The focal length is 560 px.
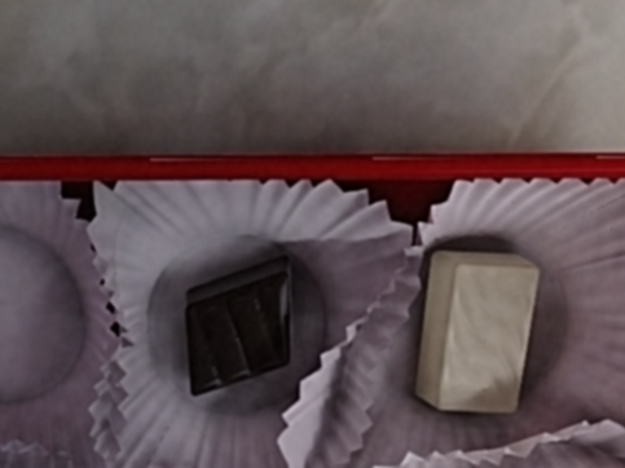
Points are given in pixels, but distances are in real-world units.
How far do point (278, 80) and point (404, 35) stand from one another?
1.14 inches

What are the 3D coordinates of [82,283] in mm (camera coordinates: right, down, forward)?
(-52, 11, 120)

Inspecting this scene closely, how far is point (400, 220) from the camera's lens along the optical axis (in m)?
0.135

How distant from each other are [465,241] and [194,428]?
0.250 feet

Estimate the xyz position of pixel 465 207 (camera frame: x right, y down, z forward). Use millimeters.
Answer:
(30, -4, 121)

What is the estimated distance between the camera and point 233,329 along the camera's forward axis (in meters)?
0.115

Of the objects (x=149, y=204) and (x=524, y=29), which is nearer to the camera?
(x=149, y=204)

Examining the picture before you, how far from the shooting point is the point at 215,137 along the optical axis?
132 millimetres

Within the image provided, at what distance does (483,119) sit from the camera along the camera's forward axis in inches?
5.44

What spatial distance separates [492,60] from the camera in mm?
137

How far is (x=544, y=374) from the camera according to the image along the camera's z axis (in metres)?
0.138

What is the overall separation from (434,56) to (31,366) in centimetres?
11.8

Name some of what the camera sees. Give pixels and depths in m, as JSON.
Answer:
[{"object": "white chocolate block", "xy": [463, 292], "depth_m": 0.122}]

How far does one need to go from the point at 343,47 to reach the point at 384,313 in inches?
2.37

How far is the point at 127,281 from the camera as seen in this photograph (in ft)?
0.378

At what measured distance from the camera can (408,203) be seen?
0.135 metres
